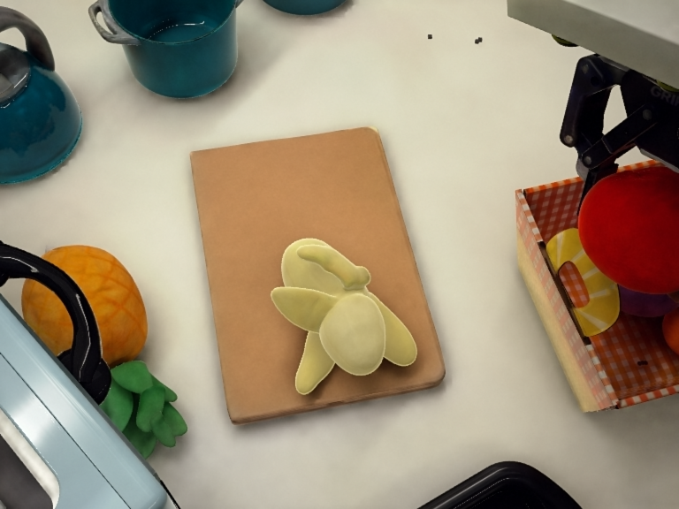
> What depth would a depth sensor at the camera report for the banana plush toy at (339, 330)? Report lengths in cm. Digits only.
55.0
> How far is the banana plush toy at (339, 330) to the surface at (274, 71)? Report lengths in cm. Digits only.
32.0
> Does the surface at (568, 322) or the teal kettle at (42, 141) sit farther from the camera?
teal kettle at (42, 141)
> how about the surface at (200, 411), is it farther than 40 cm from the camera
Yes.
> Could you estimate how far the surface at (431, 355) is from the camera? Report lengths in cm. Digits only.
60.6
> In terms of distance from the camera, does the surface at (274, 71) exceed the surface at (306, 492)?
Yes.
> Estimate the camera's range to the surface at (152, 19). Report lengths in cm. Digits only.
76.2
